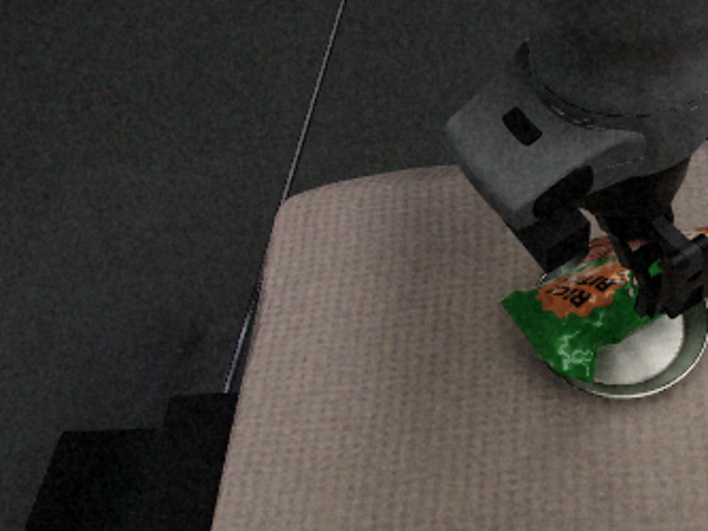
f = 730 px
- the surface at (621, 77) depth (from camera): 11.1 inches
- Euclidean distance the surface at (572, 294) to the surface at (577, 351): 1.7 inches
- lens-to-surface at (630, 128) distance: 11.9 inches
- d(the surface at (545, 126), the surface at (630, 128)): 1.5 inches
